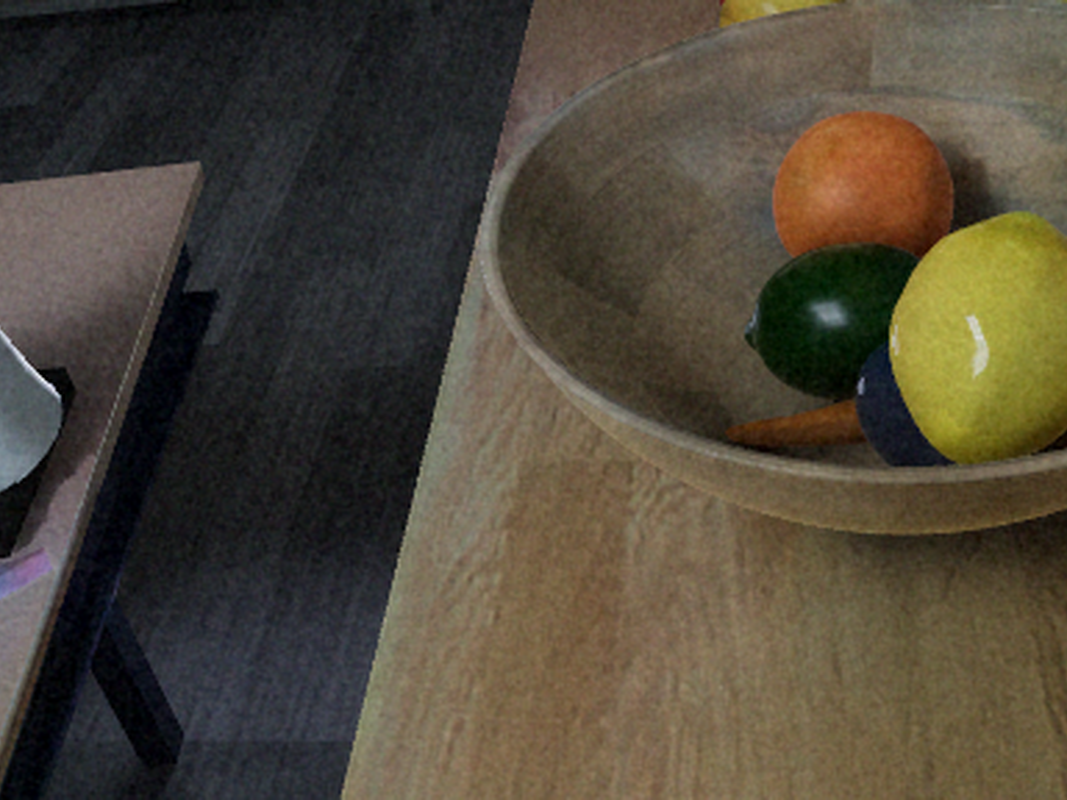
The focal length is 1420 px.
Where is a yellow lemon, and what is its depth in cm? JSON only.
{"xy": [1021, 298], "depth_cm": 43.8}
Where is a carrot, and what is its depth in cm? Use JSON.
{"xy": [823, 426], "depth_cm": 55.7}
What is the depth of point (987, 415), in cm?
44.3
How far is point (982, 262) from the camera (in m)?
0.446
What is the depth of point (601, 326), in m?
0.588
